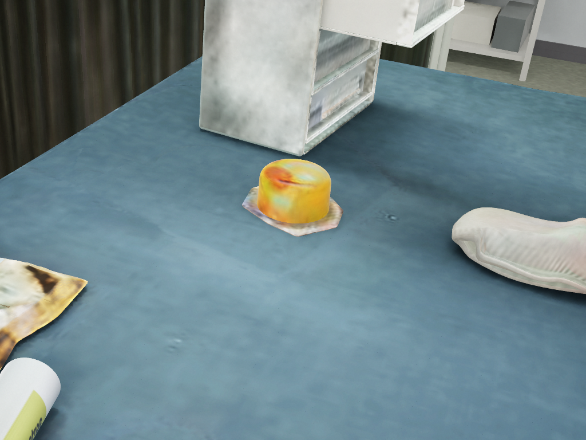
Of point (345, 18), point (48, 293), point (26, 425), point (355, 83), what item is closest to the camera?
point (26, 425)

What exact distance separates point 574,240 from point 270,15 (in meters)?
0.357

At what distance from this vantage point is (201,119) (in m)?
0.826

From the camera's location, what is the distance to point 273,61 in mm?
755

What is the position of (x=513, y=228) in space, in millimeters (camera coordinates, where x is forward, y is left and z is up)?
(615, -182, -7)

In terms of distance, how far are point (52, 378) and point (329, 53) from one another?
1.620ft

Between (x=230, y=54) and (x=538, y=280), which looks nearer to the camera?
(x=538, y=280)

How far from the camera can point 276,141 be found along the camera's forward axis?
0.794 meters

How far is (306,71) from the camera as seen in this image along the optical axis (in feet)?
2.440

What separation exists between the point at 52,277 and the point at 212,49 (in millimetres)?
338

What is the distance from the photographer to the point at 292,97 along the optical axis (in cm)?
76.3

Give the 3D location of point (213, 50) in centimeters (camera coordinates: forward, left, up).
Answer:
(78.1, 8.4, 17.8)

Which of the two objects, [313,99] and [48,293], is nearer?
[48,293]

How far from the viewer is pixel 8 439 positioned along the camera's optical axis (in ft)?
1.277

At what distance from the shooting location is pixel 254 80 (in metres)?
0.774

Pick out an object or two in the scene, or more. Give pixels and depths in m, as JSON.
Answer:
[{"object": "orange jelly", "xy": [309, 203], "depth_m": 0.657}, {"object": "pale cloth", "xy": [509, 232], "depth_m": 0.612}]

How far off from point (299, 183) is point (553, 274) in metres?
0.223

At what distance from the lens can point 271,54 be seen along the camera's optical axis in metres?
0.753
